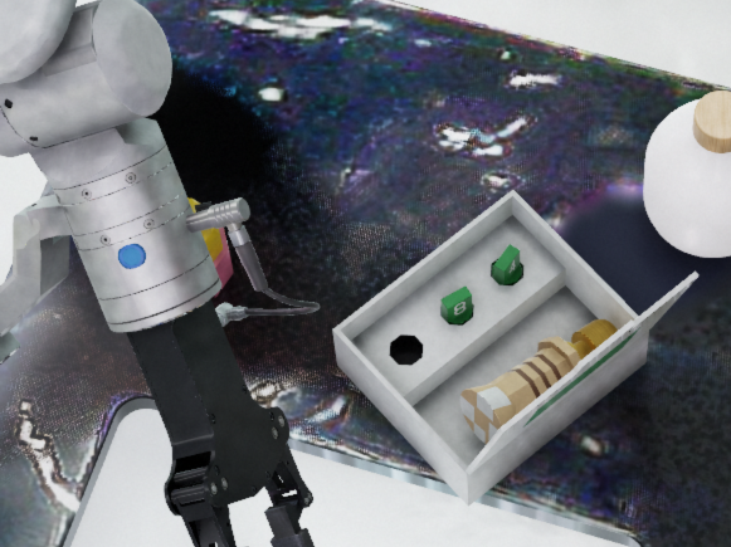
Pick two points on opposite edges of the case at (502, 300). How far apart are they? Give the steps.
True size ≈ 11.8 cm
Edges: (451, 237), (589, 408)
Size in pixels = sqrt((589 - 451)^2 + (408 - 237)^2) = 220 px
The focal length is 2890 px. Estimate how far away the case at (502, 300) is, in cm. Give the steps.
Depth = focal length * true size / size in pixels = 2890 * 11.8 / 220 = 155.0 cm
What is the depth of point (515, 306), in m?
1.56
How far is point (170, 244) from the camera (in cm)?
133.7
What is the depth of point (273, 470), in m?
1.40
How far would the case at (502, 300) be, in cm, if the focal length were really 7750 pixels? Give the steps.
Depth = focal length * true size / size in pixels = 7750 * 11.8 / 220 = 415.7 cm
